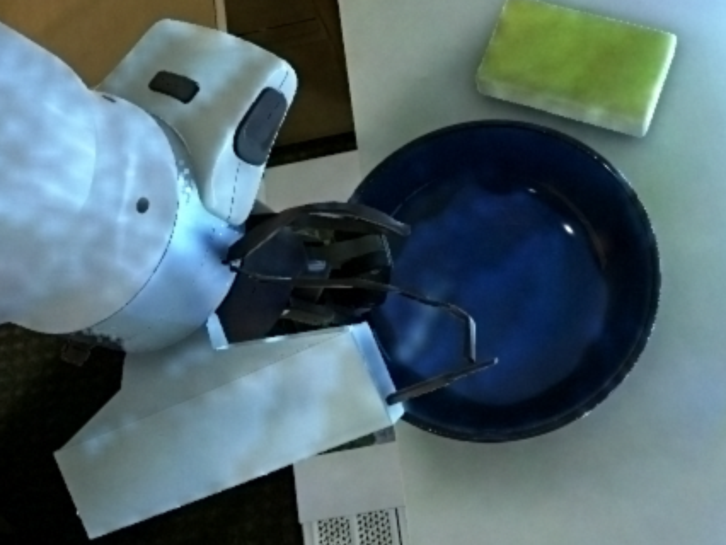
The scene depth at the spot at pixel [84, 65] is 81 centimeters.
From the lens, the spot at pixel [631, 75] is about 59 centimeters away.
Between the spot at pixel [449, 324] and the spot at pixel [334, 50], the one that lies farther from the camera is the spot at pixel [334, 50].
In terms of distance to the camera, between the spot at pixel [207, 504] and the spot at pixel [205, 385] the larger belongs to the spot at pixel [207, 504].
